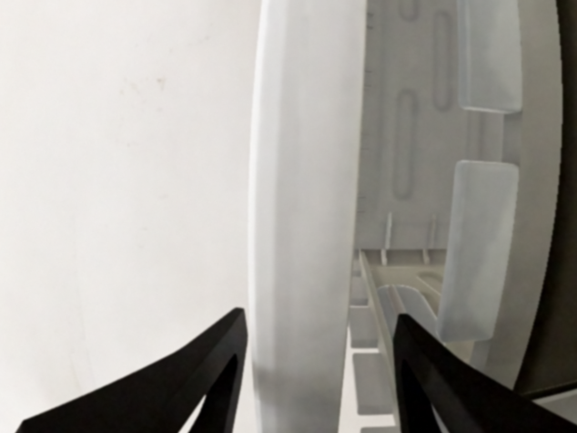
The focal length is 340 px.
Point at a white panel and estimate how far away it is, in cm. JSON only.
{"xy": [321, 43], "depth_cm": 5.9}
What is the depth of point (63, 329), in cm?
47.1
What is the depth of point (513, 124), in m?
0.092
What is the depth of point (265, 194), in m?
0.062
